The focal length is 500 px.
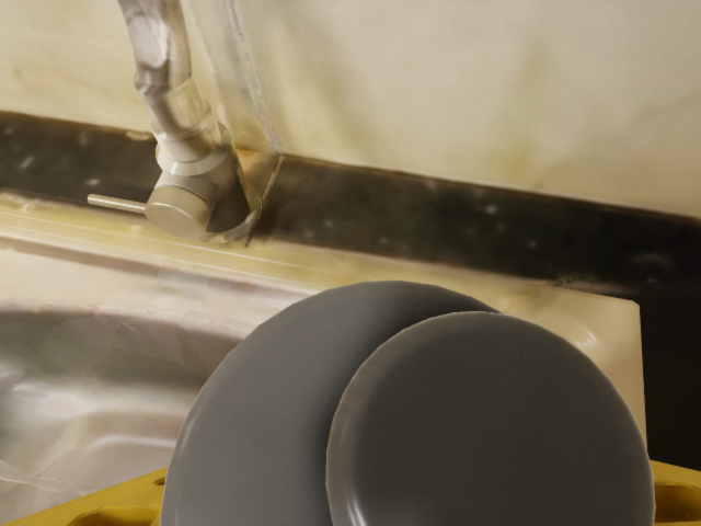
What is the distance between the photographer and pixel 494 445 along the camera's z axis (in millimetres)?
26

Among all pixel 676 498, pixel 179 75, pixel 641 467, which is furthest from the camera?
pixel 179 75

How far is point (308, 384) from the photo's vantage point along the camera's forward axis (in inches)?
1.45

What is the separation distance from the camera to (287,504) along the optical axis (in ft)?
0.109

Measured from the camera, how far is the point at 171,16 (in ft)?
0.691

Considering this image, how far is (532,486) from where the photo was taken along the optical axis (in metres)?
0.025

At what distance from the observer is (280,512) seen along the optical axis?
0.108ft

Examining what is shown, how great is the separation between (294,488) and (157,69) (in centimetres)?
23.3

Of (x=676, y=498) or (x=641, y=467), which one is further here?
(x=676, y=498)

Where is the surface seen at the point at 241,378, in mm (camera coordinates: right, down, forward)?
(-8, 9, 37)

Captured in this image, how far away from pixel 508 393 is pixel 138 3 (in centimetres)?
23.3

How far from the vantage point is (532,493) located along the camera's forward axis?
0.98 inches

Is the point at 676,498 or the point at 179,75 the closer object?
the point at 676,498

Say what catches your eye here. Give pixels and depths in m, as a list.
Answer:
- silver faucet spout (156,58): 0.222 m
- silver faucet handle (167,206): 0.256 m

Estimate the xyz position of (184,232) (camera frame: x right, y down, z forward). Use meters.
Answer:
(-0.092, -0.017, 0.276)

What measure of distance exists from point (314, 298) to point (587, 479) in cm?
2.3

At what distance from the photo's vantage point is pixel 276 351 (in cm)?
3.8
